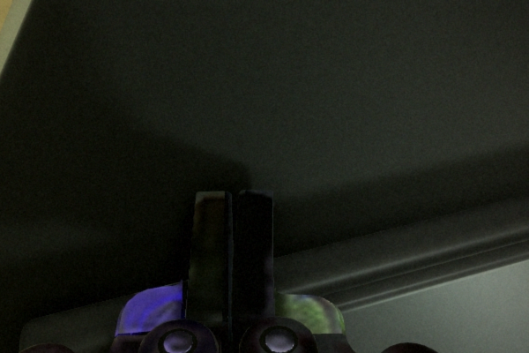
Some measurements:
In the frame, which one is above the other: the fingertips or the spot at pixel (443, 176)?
The spot at pixel (443, 176).
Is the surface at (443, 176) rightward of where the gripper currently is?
Yes.
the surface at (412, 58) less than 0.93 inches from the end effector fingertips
No.
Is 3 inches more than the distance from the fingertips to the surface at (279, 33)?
Yes.
